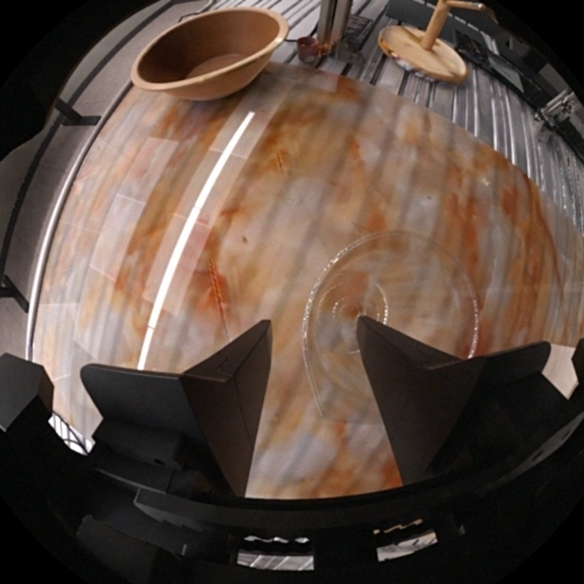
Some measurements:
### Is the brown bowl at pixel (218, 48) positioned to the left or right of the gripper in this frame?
Left.

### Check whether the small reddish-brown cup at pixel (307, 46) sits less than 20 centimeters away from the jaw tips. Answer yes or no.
No.

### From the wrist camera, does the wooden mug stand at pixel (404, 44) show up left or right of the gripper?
Right.

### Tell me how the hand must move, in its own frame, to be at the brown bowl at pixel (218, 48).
11.8 centimeters left, 30.7 centimeters up, 23.3 centimeters forward.

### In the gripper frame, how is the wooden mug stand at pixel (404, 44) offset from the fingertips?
16.1 centimeters right, 33.6 centimeters up, 23.7 centimeters forward.

